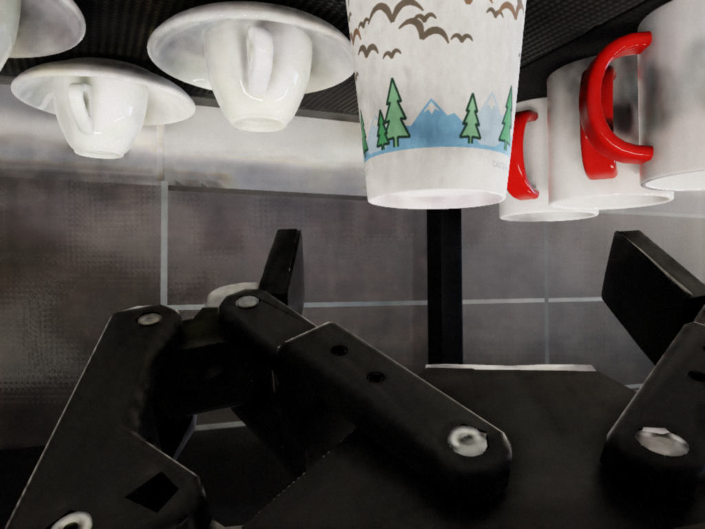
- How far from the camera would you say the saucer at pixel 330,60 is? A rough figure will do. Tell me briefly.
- 36 centimeters or so.
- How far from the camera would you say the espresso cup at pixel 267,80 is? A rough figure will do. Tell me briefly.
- 30 centimeters or so.
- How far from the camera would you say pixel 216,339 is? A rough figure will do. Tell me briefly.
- 12 centimeters or so.
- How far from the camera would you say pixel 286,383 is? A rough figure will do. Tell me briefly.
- 10 centimeters or so.
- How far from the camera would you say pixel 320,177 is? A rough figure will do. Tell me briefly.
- 54 centimeters or so.
